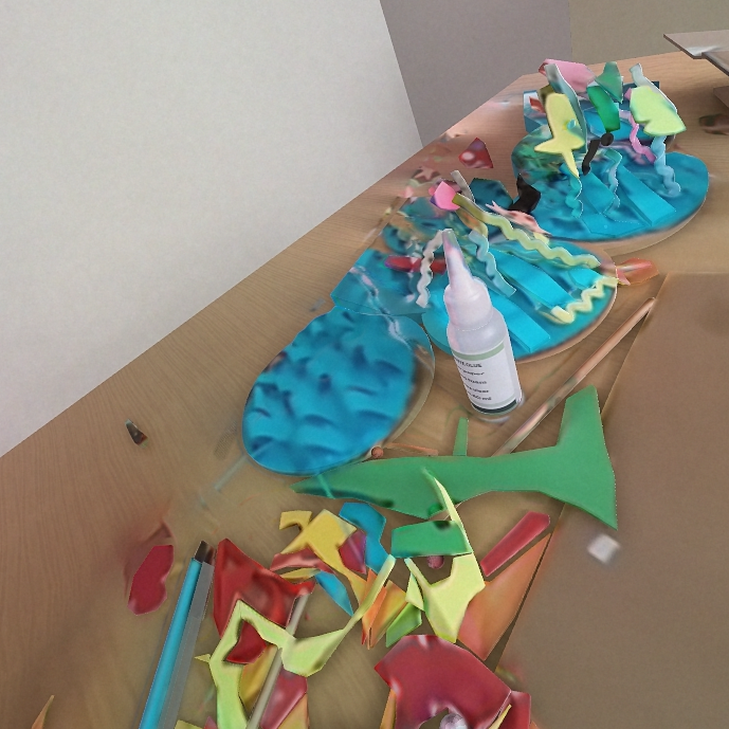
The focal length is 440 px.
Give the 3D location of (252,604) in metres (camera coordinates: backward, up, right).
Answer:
(-0.240, -0.131, -0.061)

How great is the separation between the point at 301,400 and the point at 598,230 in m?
0.273

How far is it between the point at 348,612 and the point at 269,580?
5.1 cm

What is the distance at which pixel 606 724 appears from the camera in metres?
0.153

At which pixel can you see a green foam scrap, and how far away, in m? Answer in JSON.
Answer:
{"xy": [588, 475], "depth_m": 0.217}

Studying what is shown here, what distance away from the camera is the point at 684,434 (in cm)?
21.4

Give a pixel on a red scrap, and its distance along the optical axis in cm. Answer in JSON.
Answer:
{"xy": [149, 588], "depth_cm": 28.3}

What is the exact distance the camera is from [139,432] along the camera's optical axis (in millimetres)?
410

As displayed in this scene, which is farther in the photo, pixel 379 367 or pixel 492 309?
pixel 379 367

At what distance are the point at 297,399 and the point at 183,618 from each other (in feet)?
0.525

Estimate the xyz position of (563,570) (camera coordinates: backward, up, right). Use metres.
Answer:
(-0.194, -0.093, 0.089)

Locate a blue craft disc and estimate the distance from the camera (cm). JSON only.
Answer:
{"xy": [331, 422], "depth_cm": 31.3}

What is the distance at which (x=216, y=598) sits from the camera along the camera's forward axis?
0.839 ft

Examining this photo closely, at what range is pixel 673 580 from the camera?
0.174 m

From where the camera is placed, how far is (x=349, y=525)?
255 mm

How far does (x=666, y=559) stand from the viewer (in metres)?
0.180

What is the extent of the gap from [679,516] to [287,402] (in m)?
0.263

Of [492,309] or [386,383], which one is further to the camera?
[386,383]

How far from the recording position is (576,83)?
1.238ft
